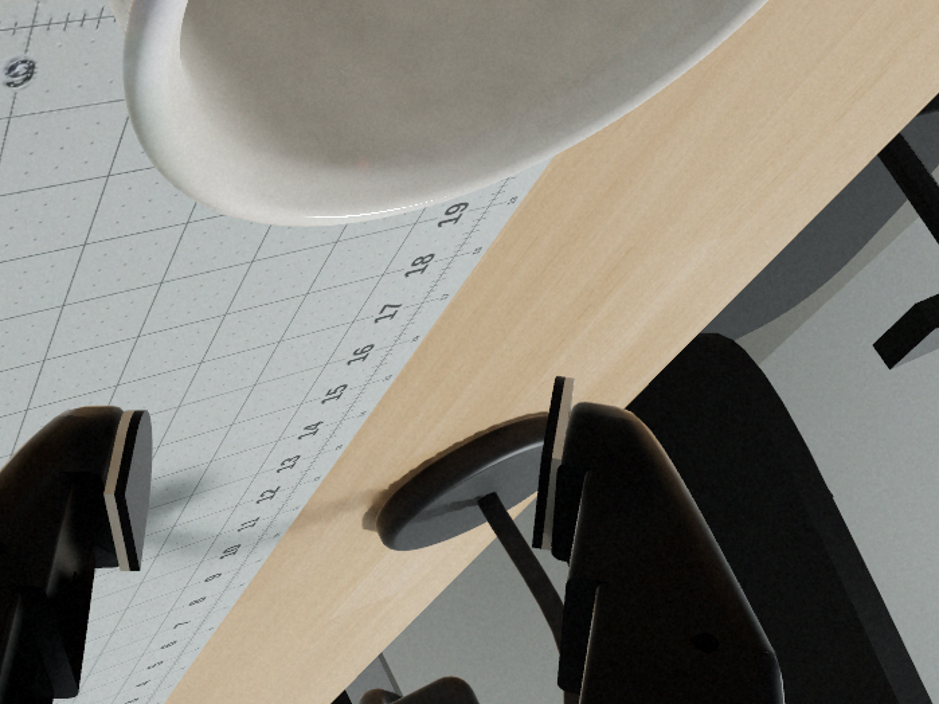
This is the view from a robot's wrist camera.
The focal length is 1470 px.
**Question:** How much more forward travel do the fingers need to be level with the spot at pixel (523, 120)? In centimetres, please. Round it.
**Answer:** ~5 centimetres

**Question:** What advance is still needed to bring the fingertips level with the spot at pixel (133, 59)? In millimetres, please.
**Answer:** ~20 millimetres

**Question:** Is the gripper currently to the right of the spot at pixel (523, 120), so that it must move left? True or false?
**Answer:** False

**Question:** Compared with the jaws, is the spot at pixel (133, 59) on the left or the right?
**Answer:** Left

